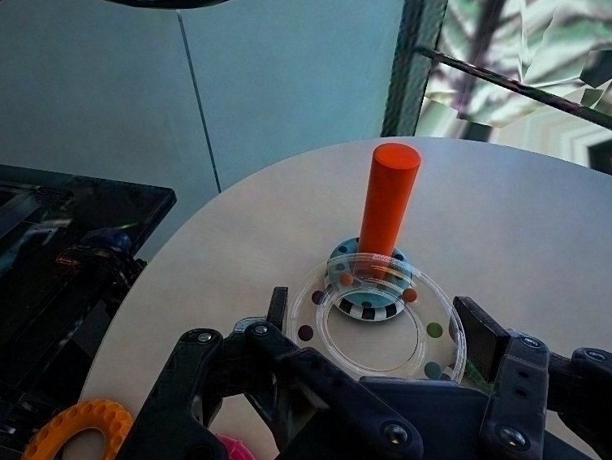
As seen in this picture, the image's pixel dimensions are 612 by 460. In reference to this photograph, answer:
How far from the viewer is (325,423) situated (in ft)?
0.261

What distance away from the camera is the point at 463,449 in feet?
0.242

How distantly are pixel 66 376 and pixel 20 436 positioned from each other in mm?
260

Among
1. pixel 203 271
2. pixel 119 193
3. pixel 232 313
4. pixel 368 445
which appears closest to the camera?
pixel 368 445

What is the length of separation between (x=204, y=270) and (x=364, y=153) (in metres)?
0.384

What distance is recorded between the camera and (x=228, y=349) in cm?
11.1

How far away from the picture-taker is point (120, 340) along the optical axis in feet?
1.167

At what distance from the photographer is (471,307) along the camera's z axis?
0.145m

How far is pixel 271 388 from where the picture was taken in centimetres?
11.7

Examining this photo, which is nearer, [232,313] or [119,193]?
[232,313]

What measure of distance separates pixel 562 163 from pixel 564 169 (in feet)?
0.068

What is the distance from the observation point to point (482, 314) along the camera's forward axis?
0.456 ft

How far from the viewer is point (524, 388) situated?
0.281 ft

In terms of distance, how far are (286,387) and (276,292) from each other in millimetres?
59

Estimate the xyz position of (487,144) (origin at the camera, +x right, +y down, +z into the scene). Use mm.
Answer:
(376, -178, 664)

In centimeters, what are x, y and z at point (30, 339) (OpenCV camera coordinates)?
(-34.7, 13.7, 40.6)

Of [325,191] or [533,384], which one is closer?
[533,384]

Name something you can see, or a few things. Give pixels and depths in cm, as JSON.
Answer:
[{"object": "orange upright post", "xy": [380, 213], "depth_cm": 29.7}]
